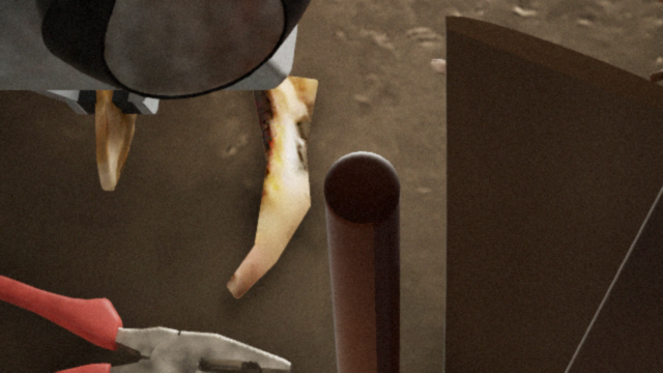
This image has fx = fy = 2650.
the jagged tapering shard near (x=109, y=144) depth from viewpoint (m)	1.159
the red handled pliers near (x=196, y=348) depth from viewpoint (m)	1.161
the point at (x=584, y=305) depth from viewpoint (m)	0.660
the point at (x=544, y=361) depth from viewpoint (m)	0.710
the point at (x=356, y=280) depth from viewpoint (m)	0.526
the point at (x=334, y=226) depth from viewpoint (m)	0.503
